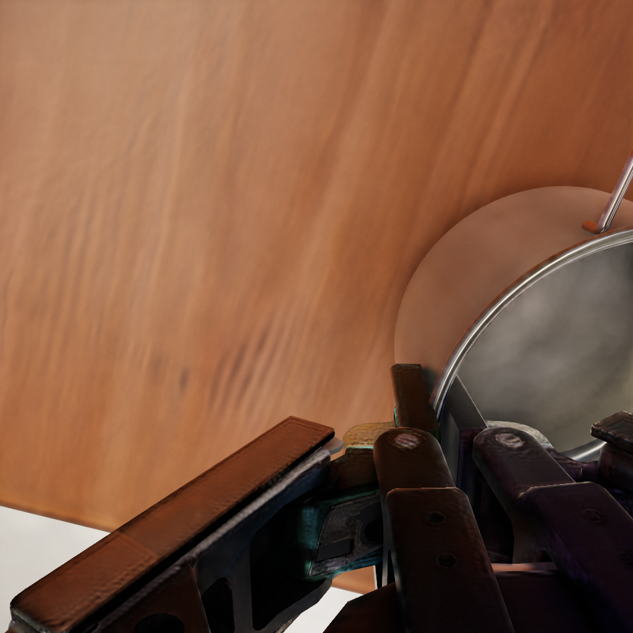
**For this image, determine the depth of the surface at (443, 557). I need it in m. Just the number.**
0.088

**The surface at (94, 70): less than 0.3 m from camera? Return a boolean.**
true

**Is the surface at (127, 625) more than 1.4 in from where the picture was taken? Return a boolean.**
true

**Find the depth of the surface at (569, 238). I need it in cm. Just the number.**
14.7

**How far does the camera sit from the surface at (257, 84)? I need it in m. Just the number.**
0.202

